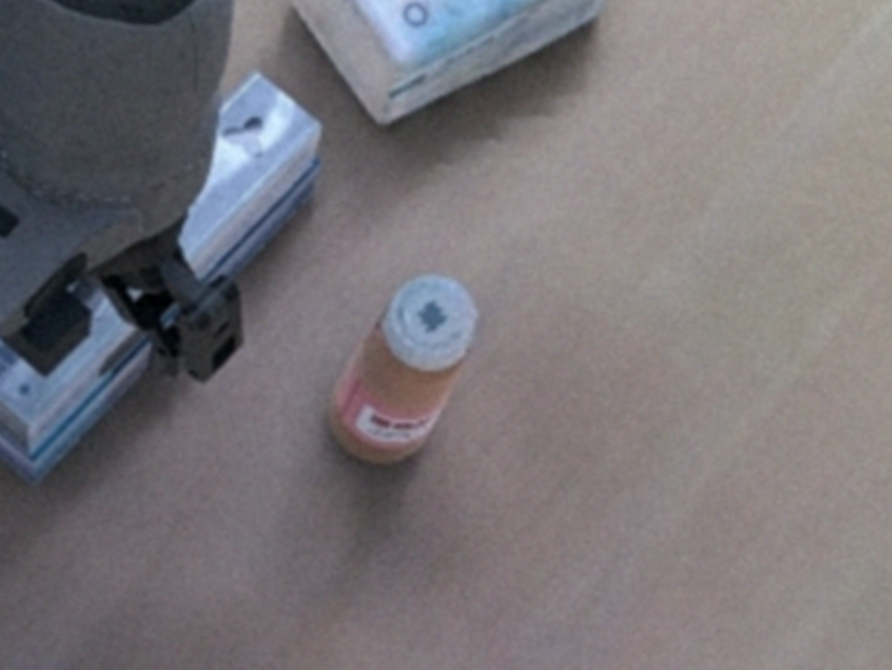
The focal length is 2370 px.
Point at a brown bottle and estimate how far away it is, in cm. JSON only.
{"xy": [378, 390], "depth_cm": 110.5}
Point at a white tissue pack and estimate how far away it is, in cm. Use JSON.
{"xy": [418, 13], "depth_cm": 120.1}
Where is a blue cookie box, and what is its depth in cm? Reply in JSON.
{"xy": [91, 409], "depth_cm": 115.1}
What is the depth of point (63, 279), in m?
0.879
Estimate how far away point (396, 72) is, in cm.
119.6
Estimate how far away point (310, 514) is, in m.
1.182
